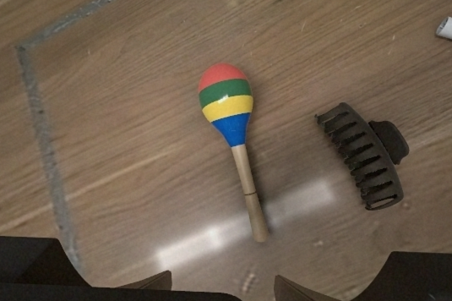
<question>From the wrist camera, does pixel (x=339, y=75) show up left or right of the gripper? Format: JSON</question>
<answer>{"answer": "right"}</answer>
<question>Side offset from my fingertips to pixel (x=170, y=83)? Report lengths in centimeters. Round it. Format: JSON Positive means left.</question>
<answer>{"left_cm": 7}</answer>
<question>Question for the scene: gripper goes 10cm ahead in its facing direction — is the colourful maraca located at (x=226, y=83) still beyond it? Format: JSON</question>
<answer>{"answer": true}</answer>
<question>The colourful maraca - up or down from the gripper axis in the wrist image? Format: JSON</question>
<answer>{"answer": "up"}</answer>
